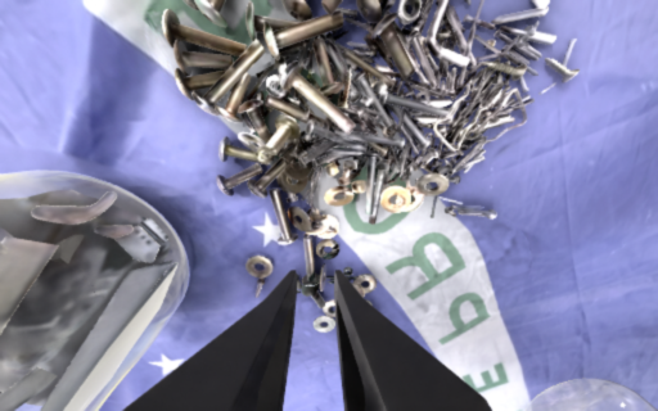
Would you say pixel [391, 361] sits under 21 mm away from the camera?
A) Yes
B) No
B

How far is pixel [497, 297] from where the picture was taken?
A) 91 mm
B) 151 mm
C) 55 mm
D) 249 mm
B

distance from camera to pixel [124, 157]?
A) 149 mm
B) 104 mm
B

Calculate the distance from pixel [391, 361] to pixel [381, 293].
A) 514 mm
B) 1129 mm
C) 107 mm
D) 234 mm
C

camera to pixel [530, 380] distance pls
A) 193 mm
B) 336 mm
A

